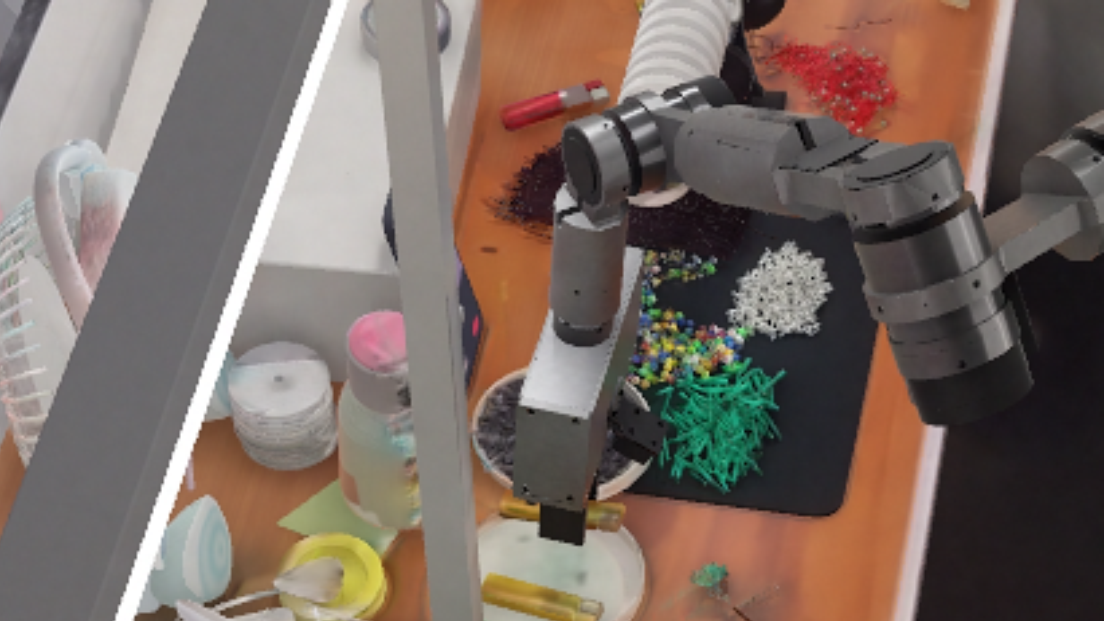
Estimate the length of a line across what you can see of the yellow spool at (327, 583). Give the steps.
Real size ≈ 6.7 cm
Edges: (279, 600), (380, 566)
Size in the image = √((380 − 279)² + (600 − 566)²) = 107 px
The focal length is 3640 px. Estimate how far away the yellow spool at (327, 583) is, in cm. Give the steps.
Distance = focal length × real size / size in the image = 3640 × 6.7 / 107 = 227.9 cm
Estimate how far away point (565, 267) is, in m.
2.076
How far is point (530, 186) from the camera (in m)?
2.511
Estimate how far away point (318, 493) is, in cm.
234.2
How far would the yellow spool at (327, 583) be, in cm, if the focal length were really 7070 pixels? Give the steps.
Distance = focal length × real size / size in the image = 7070 × 6.7 / 107 = 442.7 cm
